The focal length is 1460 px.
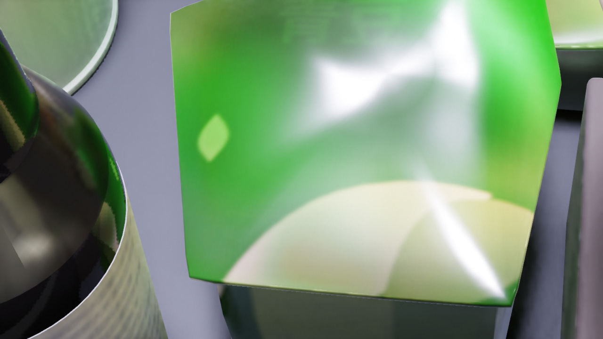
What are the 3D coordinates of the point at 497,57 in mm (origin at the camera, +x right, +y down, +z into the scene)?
(49, -28, 363)

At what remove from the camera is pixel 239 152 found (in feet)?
1.201

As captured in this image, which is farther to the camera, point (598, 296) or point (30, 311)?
point (598, 296)

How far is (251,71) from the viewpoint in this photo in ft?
1.221

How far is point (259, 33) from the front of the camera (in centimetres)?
37.6

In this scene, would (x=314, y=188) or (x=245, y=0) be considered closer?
(x=314, y=188)

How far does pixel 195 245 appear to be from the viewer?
0.362m

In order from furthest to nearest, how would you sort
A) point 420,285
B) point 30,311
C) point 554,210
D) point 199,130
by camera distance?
point 554,210
point 199,130
point 420,285
point 30,311

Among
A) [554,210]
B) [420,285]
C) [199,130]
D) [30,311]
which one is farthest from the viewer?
[554,210]

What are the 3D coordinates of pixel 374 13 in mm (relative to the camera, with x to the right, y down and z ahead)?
(19, -40, 372)

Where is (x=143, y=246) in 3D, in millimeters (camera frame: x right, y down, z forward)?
(-49, 24, 452)

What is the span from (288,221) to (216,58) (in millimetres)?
50

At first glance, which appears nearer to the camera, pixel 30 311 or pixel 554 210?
pixel 30 311

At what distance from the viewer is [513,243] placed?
34.6 cm

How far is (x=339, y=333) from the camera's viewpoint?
1.243 ft

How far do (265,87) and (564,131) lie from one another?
135mm

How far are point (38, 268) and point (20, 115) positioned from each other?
0.032 metres

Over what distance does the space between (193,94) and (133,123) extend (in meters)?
0.107

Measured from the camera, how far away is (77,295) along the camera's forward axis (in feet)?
1.002

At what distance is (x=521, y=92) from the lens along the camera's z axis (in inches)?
14.27

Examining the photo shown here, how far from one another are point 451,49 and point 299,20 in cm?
4.0

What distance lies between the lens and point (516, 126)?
359 mm
